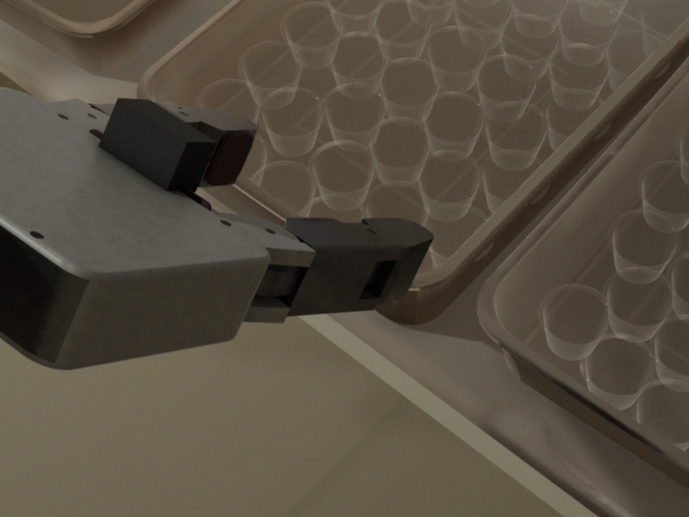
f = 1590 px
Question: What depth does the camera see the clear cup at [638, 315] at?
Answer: 38.7 inches

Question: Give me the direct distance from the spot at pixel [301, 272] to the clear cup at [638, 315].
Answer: 14.1 inches

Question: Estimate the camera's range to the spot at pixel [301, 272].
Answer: 27.1 inches

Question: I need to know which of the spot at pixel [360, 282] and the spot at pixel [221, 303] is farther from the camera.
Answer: the spot at pixel [360, 282]

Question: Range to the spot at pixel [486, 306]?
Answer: 35.9 inches

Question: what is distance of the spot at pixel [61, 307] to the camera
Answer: 21.5 inches

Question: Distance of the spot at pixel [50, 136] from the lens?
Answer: 26.0 inches

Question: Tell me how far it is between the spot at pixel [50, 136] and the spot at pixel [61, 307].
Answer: 5.3 inches

